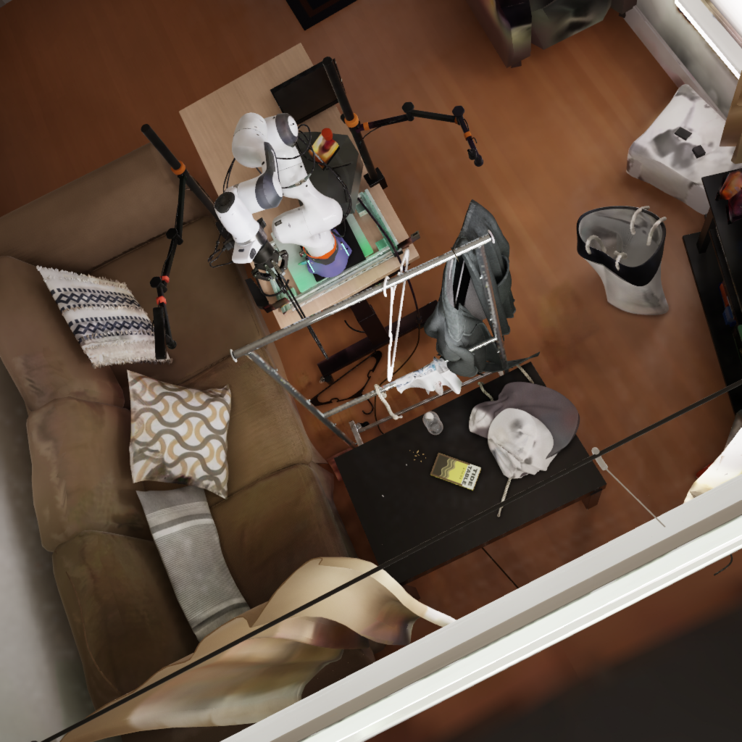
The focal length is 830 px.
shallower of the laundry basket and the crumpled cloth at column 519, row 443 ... crumpled cloth
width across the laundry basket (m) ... 0.29
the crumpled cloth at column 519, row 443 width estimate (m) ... 0.36
